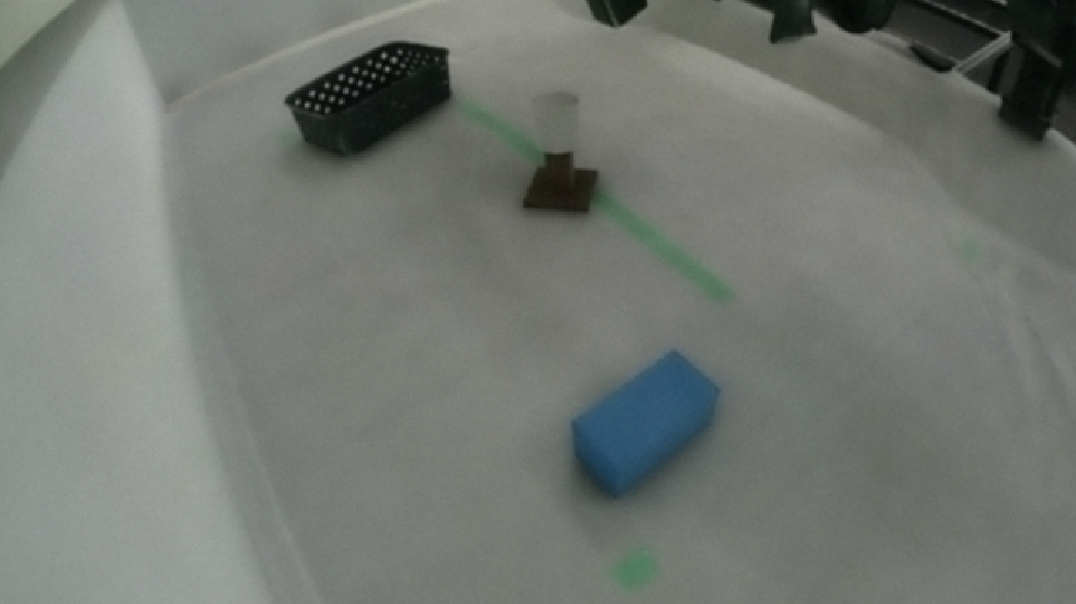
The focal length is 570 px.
1. Between the black basket and the blue block, which is further from where the shot was taken?
The black basket
2. I'd like the real length of the blue block, please. Round it.
3 inches
3. What depth does the camera see the post near <547, 193> at? Round it.
20 inches
